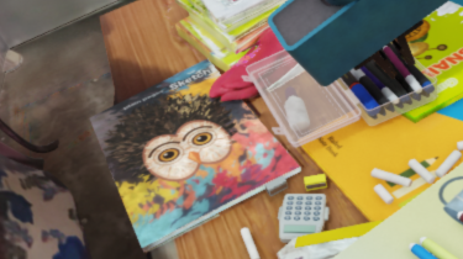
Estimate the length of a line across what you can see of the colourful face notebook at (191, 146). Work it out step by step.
Real size ≈ 18.9 cm
Opposite edges: (116, 185), (254, 114)
Size in the image = √((254 - 116)² + (185 - 114)²) = 155 px
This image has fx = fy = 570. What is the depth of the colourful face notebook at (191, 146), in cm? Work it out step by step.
Distance = focal length × real size / size in the image = 570 × 18.9 / 155 = 69.5 cm
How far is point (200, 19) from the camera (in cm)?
82.8
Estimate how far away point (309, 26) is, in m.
0.48
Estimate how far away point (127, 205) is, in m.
0.66
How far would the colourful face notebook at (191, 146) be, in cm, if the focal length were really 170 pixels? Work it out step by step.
Distance = focal length × real size / size in the image = 170 × 18.9 / 155 = 20.7 cm
